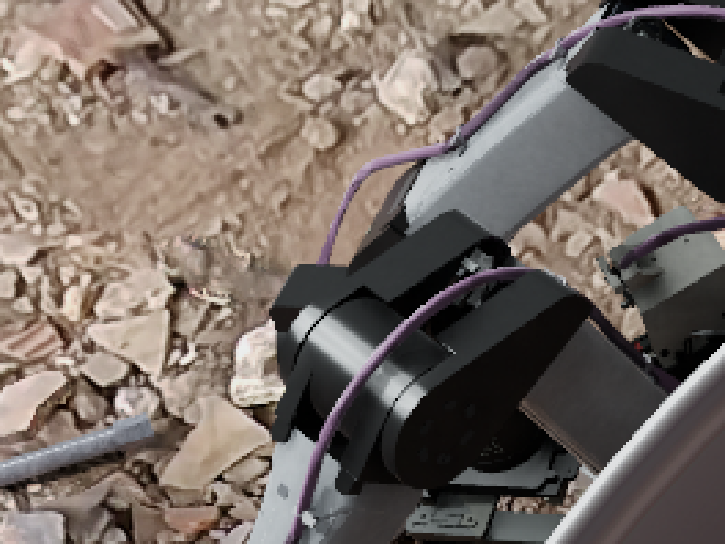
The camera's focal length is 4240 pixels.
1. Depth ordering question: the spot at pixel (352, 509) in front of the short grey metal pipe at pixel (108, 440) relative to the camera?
yes
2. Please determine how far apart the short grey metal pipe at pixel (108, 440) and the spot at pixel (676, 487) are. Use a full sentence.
The vector from the short grey metal pipe at pixel (108, 440) to the spot at pixel (676, 487) has a length of 1.14 m.
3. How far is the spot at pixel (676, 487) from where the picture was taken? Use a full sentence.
Looking through the camera, the spot at pixel (676, 487) is about 1.51 m away.
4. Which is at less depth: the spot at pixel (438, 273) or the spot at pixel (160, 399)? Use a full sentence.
Checking the spot at pixel (438, 273) against the spot at pixel (160, 399), the one with less depth is the spot at pixel (438, 273).
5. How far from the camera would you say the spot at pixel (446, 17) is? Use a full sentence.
In camera coordinates, the spot at pixel (446, 17) has a depth of 2.87 m.
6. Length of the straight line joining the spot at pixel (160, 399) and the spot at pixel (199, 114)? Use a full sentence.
distance from the spot at pixel (160, 399) to the spot at pixel (199, 114) is roughly 0.25 m
